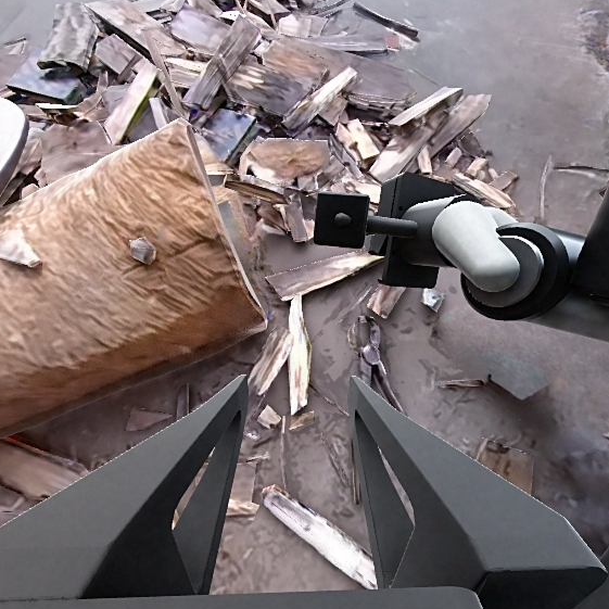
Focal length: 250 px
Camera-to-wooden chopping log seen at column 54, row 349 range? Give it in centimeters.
17.6
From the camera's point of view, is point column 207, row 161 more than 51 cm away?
No.
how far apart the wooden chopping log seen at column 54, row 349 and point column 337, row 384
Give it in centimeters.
24.6
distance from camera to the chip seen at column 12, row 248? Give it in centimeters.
18.2
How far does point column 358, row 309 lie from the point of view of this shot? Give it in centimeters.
31.5
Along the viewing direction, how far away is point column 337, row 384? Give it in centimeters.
28.7
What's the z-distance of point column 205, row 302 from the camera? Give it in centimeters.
18.6
